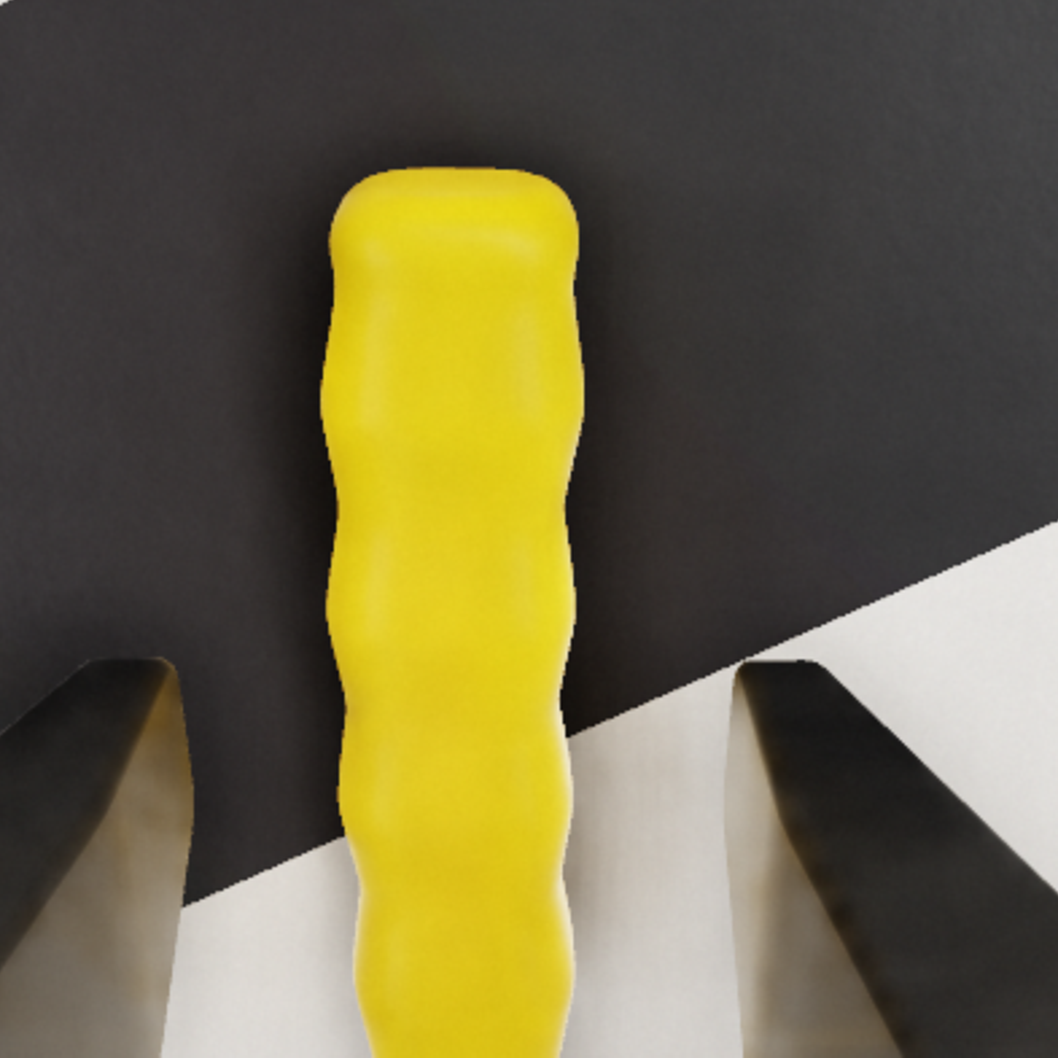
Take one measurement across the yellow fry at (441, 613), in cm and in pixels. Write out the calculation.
Physical size ≈ 1.2 cm
Opposite edges: (325, 613), (572, 613)
Size in pixels = 572 − 325 = 247 px
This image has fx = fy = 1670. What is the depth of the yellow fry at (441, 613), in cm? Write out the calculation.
Depth = focal length × physical size / size in pixels = 1670 × 1.2 / 247 = 8.1 cm
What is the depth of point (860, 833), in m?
0.066
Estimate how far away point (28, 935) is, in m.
0.061
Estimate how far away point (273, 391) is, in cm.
9.1
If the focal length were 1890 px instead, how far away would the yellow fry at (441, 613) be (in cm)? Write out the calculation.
Depth = focal length × physical size / size in pixels = 1890 × 1.2 / 247 = 9.2 cm
